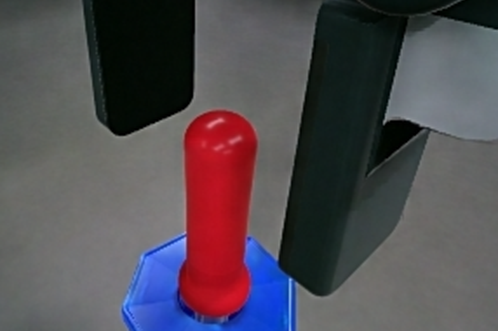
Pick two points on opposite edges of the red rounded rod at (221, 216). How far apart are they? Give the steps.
Real size: about 1.1 cm
Edges: (186, 215), (248, 218)
Size in pixels = sqrt((248 - 186)^2 + (218 - 215)^2) = 62 px
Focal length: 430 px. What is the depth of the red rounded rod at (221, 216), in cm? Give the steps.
Distance from the camera = focal length * real size / size in pixels = 430 * 1.1 / 62 = 7.6 cm
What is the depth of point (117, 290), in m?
0.213
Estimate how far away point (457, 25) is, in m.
0.033
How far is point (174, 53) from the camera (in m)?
0.087
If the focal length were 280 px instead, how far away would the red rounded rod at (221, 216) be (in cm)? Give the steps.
Distance from the camera = focal length * real size / size in pixels = 280 * 1.1 / 62 = 5.0 cm
